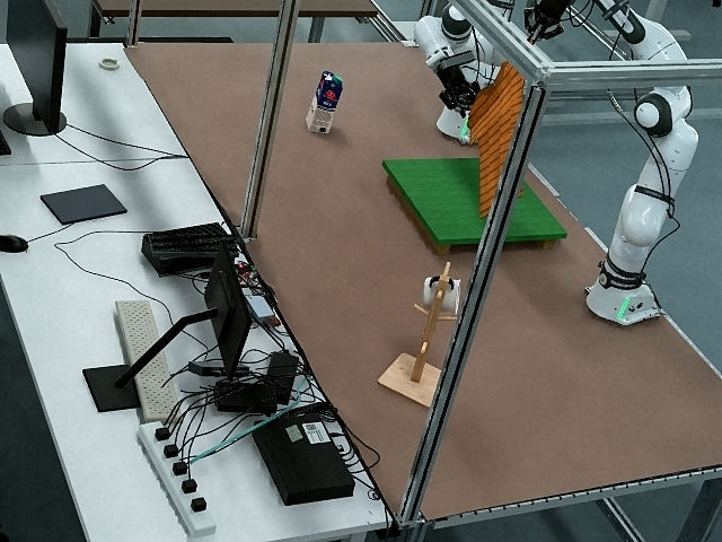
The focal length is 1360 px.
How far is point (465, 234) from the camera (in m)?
4.18
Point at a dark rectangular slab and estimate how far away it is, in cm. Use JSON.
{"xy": [97, 201], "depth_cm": 404.8}
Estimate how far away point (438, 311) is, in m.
3.51
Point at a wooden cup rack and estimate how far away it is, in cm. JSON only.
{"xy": [406, 383], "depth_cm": 363.3}
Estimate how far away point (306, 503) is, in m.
3.21
